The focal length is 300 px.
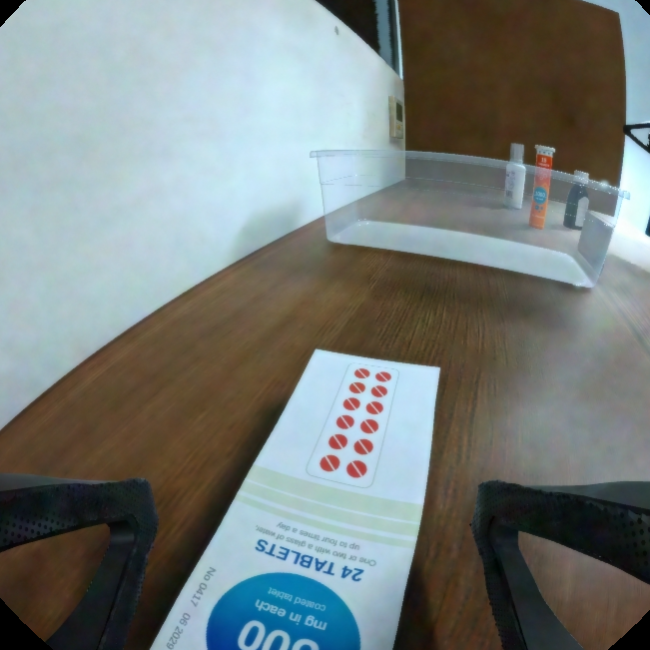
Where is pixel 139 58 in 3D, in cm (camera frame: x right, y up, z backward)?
(-13.5, 18.7, -12.3)

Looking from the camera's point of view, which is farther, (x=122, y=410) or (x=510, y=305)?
(x=510, y=305)

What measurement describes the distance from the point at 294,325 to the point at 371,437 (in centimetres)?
11.1

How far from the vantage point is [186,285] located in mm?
238

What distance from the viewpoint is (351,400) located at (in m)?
0.099

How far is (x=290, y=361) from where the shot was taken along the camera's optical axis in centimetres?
15.6

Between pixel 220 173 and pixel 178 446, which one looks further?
pixel 220 173

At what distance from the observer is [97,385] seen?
139 millimetres

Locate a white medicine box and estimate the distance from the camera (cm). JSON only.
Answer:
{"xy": [318, 511], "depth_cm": 6.6}

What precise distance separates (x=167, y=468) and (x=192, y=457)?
0.012 m

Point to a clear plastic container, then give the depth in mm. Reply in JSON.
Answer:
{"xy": [494, 200], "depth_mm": 211}

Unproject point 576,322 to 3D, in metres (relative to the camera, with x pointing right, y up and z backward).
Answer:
(0.185, 0.000, -0.167)

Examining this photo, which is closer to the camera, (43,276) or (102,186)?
(43,276)

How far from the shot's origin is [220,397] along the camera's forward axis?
13.5 cm

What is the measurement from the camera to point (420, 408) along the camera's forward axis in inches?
3.65

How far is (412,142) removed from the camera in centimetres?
85.3

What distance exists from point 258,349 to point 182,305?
0.095 metres

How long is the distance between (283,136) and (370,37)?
1.994ft

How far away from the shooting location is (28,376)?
120 millimetres
